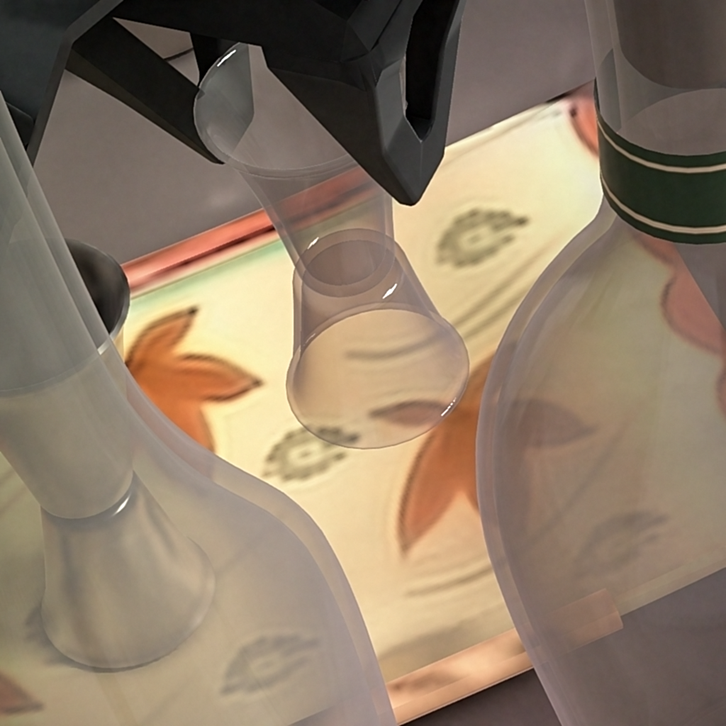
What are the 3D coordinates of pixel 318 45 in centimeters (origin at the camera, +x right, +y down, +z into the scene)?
(-0.7, -5.2, 42.4)

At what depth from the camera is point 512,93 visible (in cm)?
66.4

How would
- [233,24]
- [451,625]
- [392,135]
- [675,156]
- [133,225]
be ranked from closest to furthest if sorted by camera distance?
[675,156] < [233,24] < [392,135] < [451,625] < [133,225]

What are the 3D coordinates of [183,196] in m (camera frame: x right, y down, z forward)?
(-0.046, -0.043, 0.661)

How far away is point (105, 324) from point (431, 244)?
11.8cm

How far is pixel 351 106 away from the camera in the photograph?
44.1 centimetres

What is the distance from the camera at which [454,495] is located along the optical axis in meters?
0.566

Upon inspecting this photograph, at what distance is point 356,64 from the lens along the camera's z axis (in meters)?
0.424

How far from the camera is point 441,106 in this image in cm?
49.2

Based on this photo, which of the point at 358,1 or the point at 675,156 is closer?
the point at 675,156

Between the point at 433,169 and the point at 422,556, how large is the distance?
0.316ft

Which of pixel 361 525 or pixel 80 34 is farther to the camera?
pixel 361 525

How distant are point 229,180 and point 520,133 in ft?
0.277

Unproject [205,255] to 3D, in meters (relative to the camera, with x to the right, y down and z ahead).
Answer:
(-0.037, -0.025, 0.609)

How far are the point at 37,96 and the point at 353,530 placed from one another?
192 mm

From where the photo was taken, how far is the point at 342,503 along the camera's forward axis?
22.48 inches

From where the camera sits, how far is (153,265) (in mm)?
607

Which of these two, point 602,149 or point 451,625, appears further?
point 451,625

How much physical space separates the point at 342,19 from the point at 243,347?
19.6cm

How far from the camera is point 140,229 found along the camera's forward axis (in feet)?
2.153

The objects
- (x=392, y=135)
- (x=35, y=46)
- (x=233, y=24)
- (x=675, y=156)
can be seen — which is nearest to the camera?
(x=675, y=156)

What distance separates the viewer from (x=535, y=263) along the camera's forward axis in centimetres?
60.2
